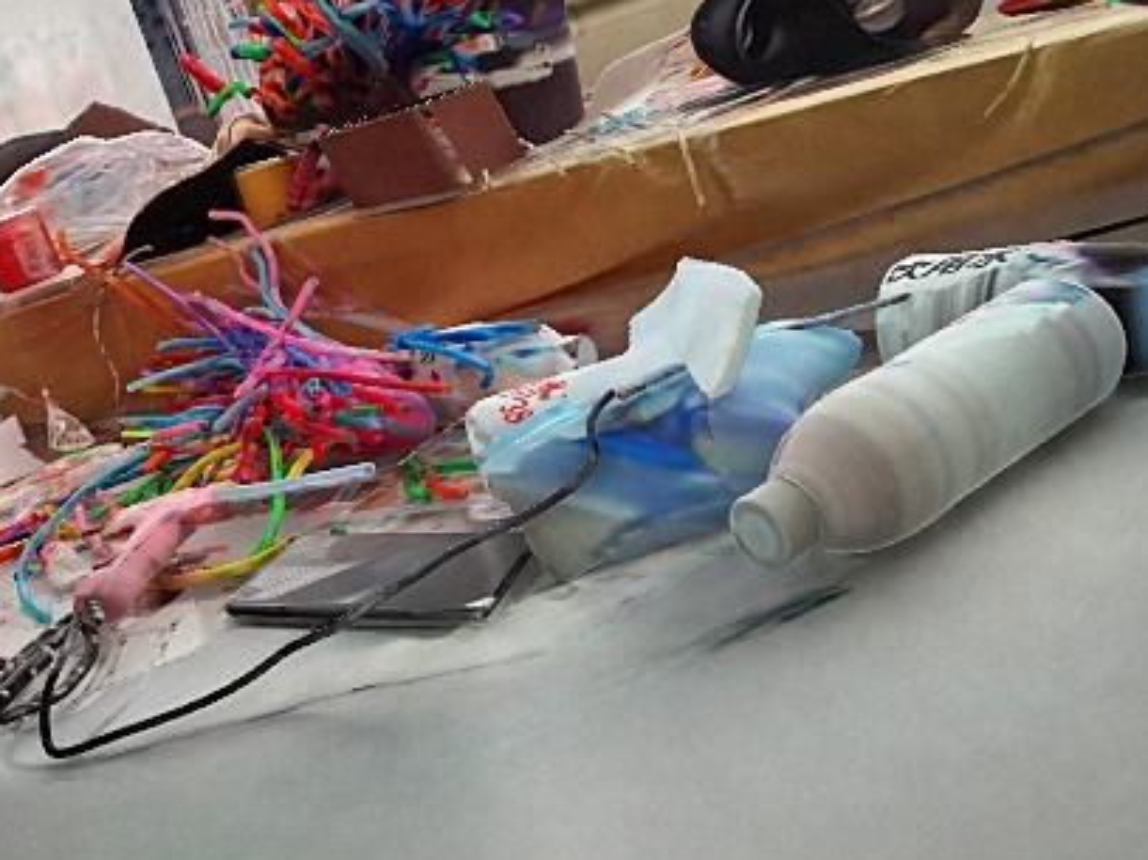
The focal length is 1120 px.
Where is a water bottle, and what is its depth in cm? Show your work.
Position in the image: (904, 441)
Edge pixels: (886, 360), (966, 495)
Apparent size = sqrt((966 - 886)^2 + (495 - 360)^2) = 157 px
True size ≈ 6.0 cm
Distance = focal length * true size / apparent size = 1120 * 6.0 / 157 = 42.8 cm
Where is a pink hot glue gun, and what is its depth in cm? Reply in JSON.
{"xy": [148, 542], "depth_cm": 59.0}
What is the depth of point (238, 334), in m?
0.814
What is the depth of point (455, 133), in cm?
78.0
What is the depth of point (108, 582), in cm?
56.0
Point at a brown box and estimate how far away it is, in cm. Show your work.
Position in the image: (455, 139)
Edge pixels: (335, 173), (508, 121)
Apparent size = sqrt((508 - 335)^2 + (173 - 121)^2) = 181 px
True size ≈ 13.2 cm
Distance = focal length * true size / apparent size = 1120 * 13.2 / 181 = 81.7 cm
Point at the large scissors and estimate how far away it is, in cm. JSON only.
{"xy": [18, 680], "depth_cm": 52.5}
